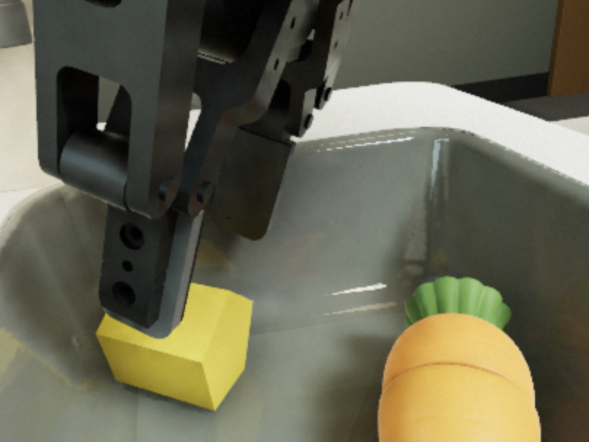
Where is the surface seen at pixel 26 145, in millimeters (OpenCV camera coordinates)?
(-110, -31, 214)

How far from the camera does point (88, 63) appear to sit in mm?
85

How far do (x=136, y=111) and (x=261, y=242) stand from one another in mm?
142

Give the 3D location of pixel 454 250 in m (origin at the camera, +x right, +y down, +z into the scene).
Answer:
(0.060, 0.012, 0.226)

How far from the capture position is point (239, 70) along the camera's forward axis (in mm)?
112

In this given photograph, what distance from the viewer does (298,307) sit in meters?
0.227

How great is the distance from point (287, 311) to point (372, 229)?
48 mm

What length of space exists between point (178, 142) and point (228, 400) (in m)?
0.114

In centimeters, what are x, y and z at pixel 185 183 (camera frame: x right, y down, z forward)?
(-2.3, -0.8, 11.1)

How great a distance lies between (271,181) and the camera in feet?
0.620

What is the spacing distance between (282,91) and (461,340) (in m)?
0.096

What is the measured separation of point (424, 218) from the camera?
234 mm

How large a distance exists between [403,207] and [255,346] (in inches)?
3.26

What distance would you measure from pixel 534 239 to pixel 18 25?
0.583 ft

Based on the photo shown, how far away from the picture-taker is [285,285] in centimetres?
22.9

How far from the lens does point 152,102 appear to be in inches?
3.30

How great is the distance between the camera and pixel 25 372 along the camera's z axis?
0.137 meters

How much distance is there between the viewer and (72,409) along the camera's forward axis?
0.157m
